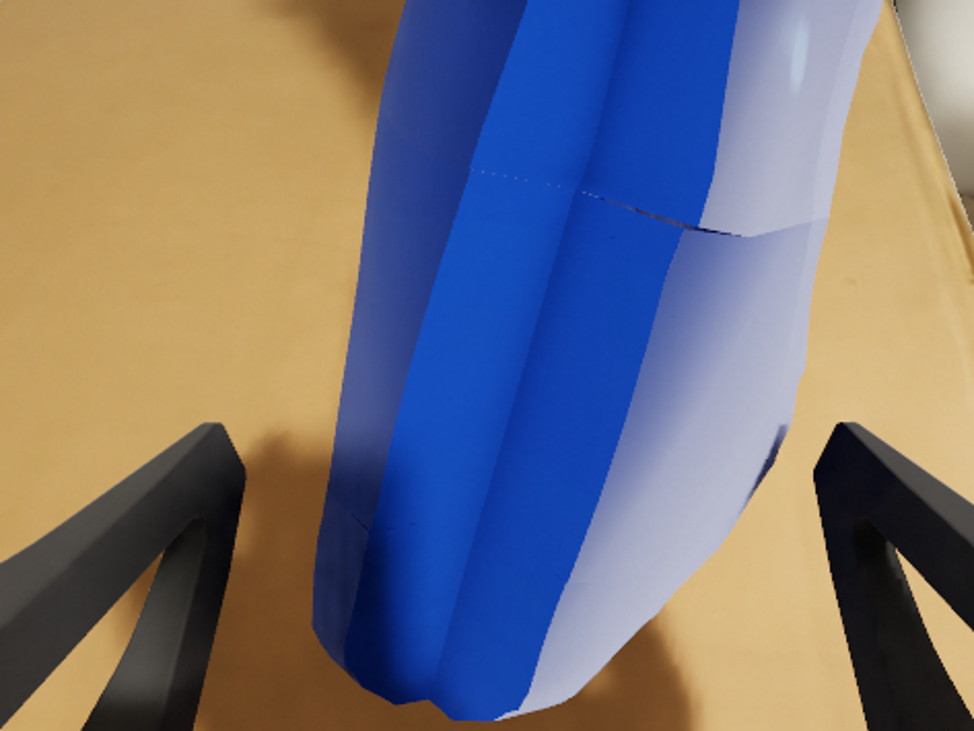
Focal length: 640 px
Is the robot's tool lined up with pixel (804,178), allowing 0.9in of error? Answer in JSON.
Answer: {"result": false}
my fingertips and pixel (421,17), less than 2in apart? Answer in JSON.
Answer: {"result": false}
Pixel (793,346), left or right of the fingertips, and how much? [inches] Answer in JSON. Count right as positive.
Answer: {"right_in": 1.8}
From the fingertips, how far forward (along the gripper axis) is pixel (804,178)? [inches] Answer in JSON.
Answer: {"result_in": 0.8}
If we only count the gripper's forward direction, how far is pixel (793,346) from the fingertips? [inches] Answer in JSON.
Answer: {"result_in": 0.5}
